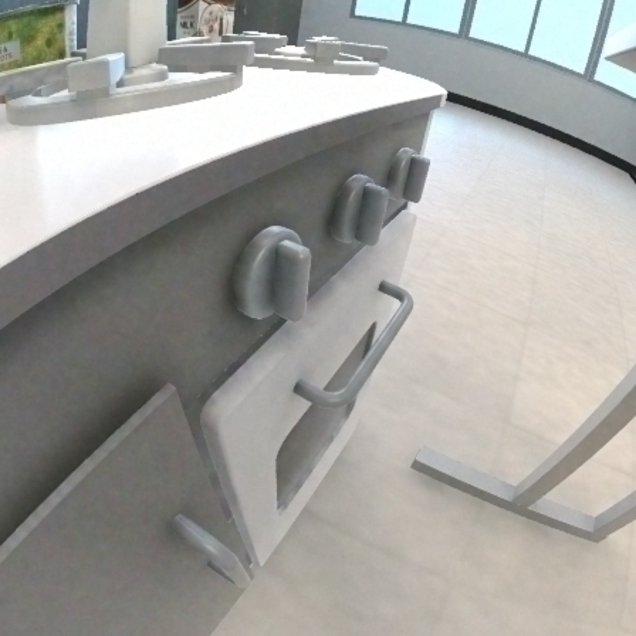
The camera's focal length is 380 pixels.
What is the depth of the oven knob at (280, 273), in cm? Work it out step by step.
Real span ≈ 2.6 cm
Opposite edges: (235, 269), (309, 276)
Span in pixels = √((309 − 235)² + (276 − 269)²) = 74 px
Depth = focal length × real span / span in pixels = 380 × 2.6 / 74 = 13.4 cm
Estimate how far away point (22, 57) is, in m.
0.136
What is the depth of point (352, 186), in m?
0.181
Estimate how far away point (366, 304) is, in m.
0.274
